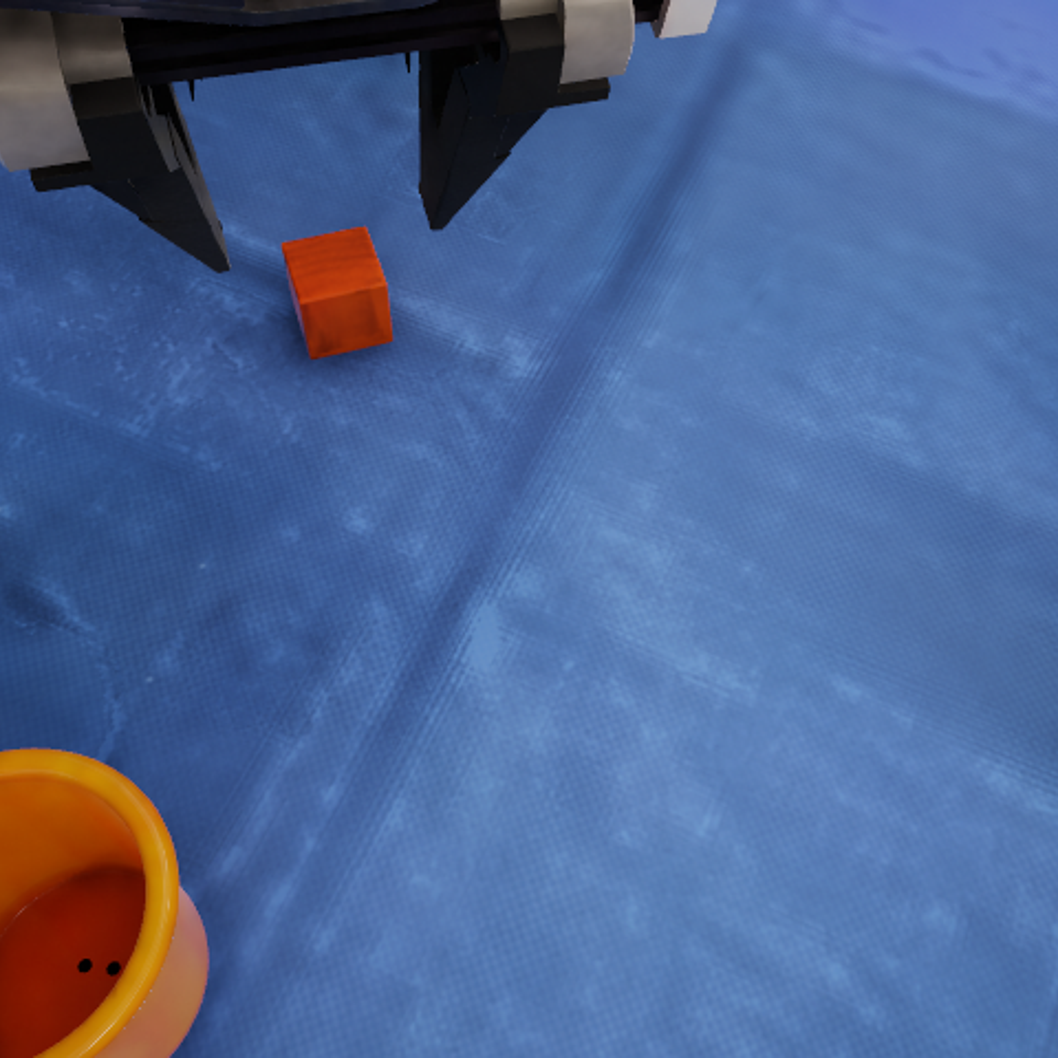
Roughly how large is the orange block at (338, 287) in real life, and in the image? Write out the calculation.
Actual span: about 3.4 cm
Edges: (326, 234), (353, 350)
Span in pixels = sqrt((353 - 326)^2 + (350 - 234)^2) = 119 px
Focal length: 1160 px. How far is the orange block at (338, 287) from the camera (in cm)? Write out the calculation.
Distance = focal length * actual span / span in pixels = 1160 * 3.4 / 119 = 33.1 cm
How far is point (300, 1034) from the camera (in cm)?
24.6
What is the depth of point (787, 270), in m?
0.372
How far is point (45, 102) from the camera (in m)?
0.192
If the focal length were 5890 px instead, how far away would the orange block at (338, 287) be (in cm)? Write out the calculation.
Distance = focal length * actual span / span in pixels = 5890 * 3.4 / 119 = 168.3 cm
